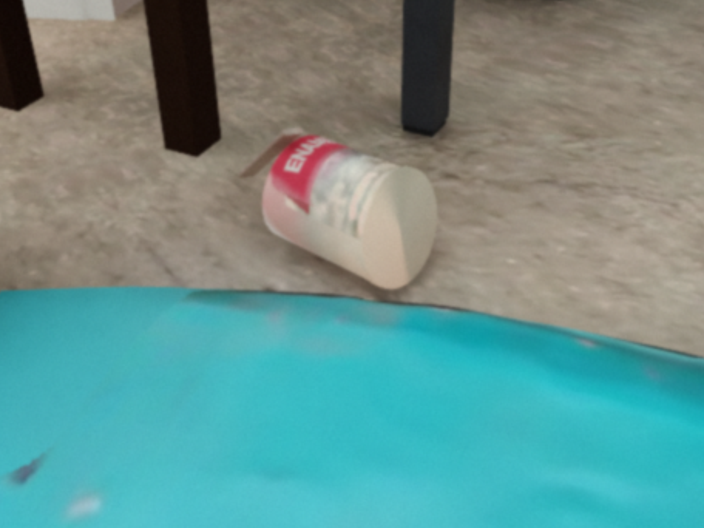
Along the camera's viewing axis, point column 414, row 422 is 66 cm out.
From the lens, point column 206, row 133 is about 105 cm away.
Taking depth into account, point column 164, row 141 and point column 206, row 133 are 5 cm apart.
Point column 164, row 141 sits 106 cm from the camera.
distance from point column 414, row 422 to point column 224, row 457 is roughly 14 cm
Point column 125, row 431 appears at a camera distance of 68 cm.
